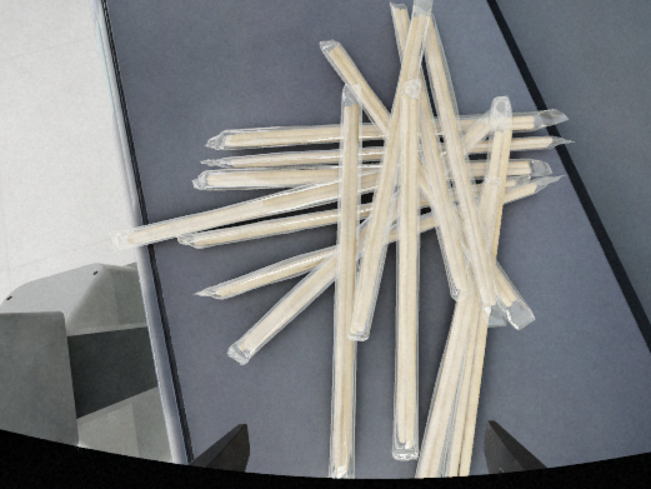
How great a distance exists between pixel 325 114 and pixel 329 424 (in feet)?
0.70

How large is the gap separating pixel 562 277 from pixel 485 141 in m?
0.11

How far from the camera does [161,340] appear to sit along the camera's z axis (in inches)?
9.34

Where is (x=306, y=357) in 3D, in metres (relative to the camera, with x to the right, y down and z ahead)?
(-0.007, 0.072, 0.221)

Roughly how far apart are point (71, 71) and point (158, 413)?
4.208 ft

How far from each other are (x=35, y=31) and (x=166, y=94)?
1.66m

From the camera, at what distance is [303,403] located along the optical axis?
0.22 m

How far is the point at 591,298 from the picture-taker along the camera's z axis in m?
0.19

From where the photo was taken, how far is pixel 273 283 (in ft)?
0.76

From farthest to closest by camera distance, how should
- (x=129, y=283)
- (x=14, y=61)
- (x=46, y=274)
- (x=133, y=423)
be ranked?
(x=14, y=61), (x=46, y=274), (x=129, y=283), (x=133, y=423)

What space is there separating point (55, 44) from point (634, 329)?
6.209ft

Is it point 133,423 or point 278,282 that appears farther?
point 133,423

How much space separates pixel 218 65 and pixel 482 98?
20.8cm

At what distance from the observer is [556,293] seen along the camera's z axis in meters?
0.20

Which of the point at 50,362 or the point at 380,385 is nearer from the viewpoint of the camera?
the point at 380,385

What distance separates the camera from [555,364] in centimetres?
19.3

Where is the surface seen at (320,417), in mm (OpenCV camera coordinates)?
(2, 108, 213)

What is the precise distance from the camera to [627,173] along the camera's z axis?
0.17 metres

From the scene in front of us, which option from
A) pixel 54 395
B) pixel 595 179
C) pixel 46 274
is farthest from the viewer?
pixel 46 274

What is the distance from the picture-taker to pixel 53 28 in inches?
56.05

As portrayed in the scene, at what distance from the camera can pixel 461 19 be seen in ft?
0.80

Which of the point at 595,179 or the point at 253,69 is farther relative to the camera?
the point at 253,69

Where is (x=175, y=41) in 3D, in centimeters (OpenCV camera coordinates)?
(-11.2, -16.2, 27.8)
